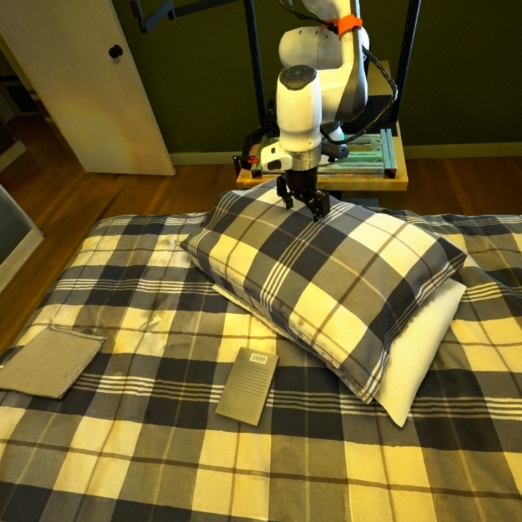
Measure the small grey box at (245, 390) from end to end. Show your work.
Actual span: about 17.2 cm
Endpoints: (235, 422), (259, 351)
Span in the image = sqrt((259 - 235)^2 + (422 - 351)^2) = 75 px
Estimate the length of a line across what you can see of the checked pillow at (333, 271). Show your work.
Actual span: about 62.0 cm
Endpoints: (220, 193), (407, 322)
Span in the image = sqrt((407 - 220)^2 + (322 - 193)^2) = 227 px
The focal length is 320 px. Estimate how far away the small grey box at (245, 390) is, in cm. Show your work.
Distance from the camera = focal length * actual span / span in the image = 320 * 17.2 / 75 = 73.4 cm
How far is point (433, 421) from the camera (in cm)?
68.6
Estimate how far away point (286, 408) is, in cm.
73.9
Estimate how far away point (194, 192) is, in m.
2.457
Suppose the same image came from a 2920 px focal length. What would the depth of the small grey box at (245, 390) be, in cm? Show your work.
Distance from the camera = focal length * actual span / span in the image = 2920 * 17.2 / 75 = 669.7 cm
